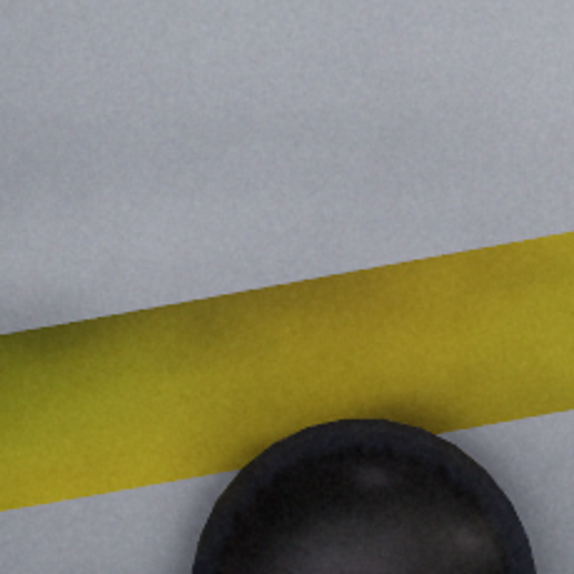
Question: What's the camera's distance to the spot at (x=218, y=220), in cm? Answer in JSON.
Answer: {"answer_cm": 12.2}

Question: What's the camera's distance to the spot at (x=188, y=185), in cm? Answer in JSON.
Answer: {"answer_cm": 12.3}

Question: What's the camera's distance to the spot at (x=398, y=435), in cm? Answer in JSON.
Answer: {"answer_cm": 11.5}

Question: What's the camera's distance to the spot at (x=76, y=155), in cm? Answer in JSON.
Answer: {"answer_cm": 12.4}

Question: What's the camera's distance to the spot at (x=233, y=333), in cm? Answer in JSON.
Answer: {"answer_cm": 12.1}

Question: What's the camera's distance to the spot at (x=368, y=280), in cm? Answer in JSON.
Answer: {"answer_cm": 12.0}

